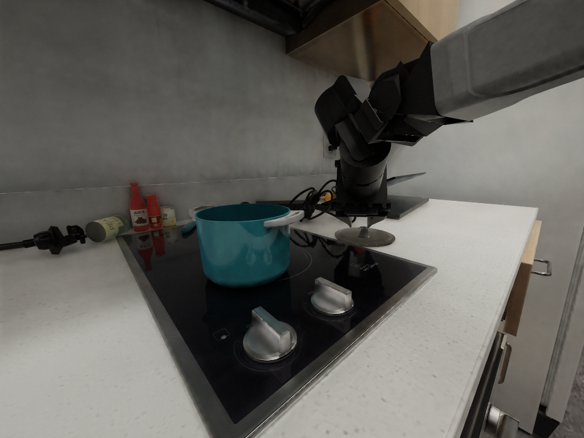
[INFO] the teal pot located at (254, 251) depth (cm): 23.9
[INFO] farther one between the red bottle located at (137, 223) and the stove knob located at (340, 304): red bottle
[INFO] depth excess of the grey pot lid located at (369, 234) over the spot at pixel (231, 393) (cm): 29.2
[INFO] direct distance the spot at pixel (547, 397)–the grey pot lid located at (369, 234) (cm): 104.4
[INFO] camera-to-green yellow container located at (108, 228) distance (cm): 44.4
[INFO] the spot at pixel (527, 323) depth (cm): 81.2
[INFO] the spot at pixel (191, 325) camera depth (cm): 19.9
[INFO] the spot at pixel (13, 85) camera depth (cm): 39.5
